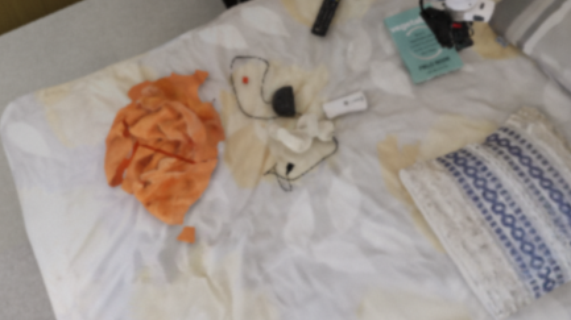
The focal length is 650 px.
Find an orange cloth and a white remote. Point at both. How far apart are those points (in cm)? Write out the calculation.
Orange cloth: at (162, 129), depth: about 187.4 cm
White remote: at (336, 107), depth: about 200.4 cm
Gap across the image: about 53.2 cm
Depth gap = 200.4 - 187.4 = 13.0 cm
Total distance = sqrt(gap across the image^2 + depth gap^2) = sqrt(53.2^2 + 13.0^2) = 54.8 cm
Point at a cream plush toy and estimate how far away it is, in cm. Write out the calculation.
Pixel: (314, 125)
Opposite edges: (279, 140), (333, 122)
Apparent span = sqrt((333 - 279)^2 + (140 - 122)^2) = 57 px
Actual span: about 17.6 cm
Distance = focal length * actual span / apparent span = 650 * 17.6 / 57 = 200.7 cm
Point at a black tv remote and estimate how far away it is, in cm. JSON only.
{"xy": [329, 7], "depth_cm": 211.8}
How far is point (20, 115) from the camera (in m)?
2.096
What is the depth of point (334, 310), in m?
1.830
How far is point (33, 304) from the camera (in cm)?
256.8
